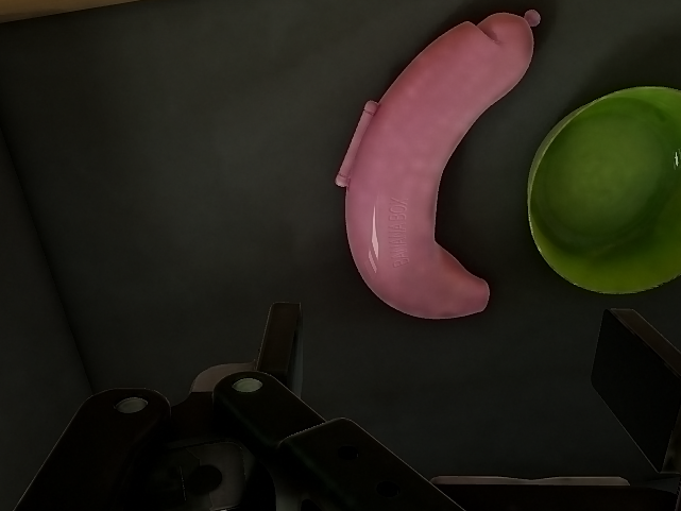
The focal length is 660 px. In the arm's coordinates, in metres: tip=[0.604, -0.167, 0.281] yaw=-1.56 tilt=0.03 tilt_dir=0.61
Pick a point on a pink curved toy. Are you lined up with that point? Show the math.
Pink curved toy: at (426, 137)
Going straight down, the gripper lands at: (389, 174)
Error right in the image ≈ 0.019 m
Error up in the image ≈ 0.022 m
Image right, in the arm's axes = (cos(yaw), sin(yaw)) = (cos(-1.56), sin(-1.56)) = (0.011, -1.000)
Image up, in the arm's axes = (-sin(yaw), cos(yaw)) = (1.000, 0.011)
Move = error right * image right + error up * image up = 0.019 * (0.011, -1.000) + 0.022 * (1.000, 0.011) = (0.022, -0.019) m
New position = tip + move = (0.604, -0.167) + (0.022, -0.019) = (0.626, -0.186) m
Distance to move = sqrt(0.022^2 + (-0.019)^2) = 0.029 m
Lined up (within 0.02 m)? 0.029 >= 0.02, so no
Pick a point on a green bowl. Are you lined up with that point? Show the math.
Green bowl: at (592, 192)
Going straight down, the gripper lands at: (389, 174)
Error right in the image ≈ 0.134 m
Error up in the image ≈ -0.015 m
Image right, in the arm's axes = (cos(yaw), sin(yaw)) = (cos(-1.56), sin(-1.56)) = (0.011, -1.000)
Image up, in the arm's axes = (-sin(yaw), cos(yaw)) = (1.000, 0.011)
Move = error right * image right + error up * image up = 0.134 * (0.011, -1.000) + (-0.015) * (1.000, 0.011) = (-0.014, -0.134) m
New position = tip + move = (0.604, -0.167) + (-0.014, -0.134) = (0.590, -0.301) m
Distance to move = sqrt((-0.014)^2 + (-0.134)^2) = 0.135 m
Lined up (within 0.02 m)? 0.135 >= 0.02, so no
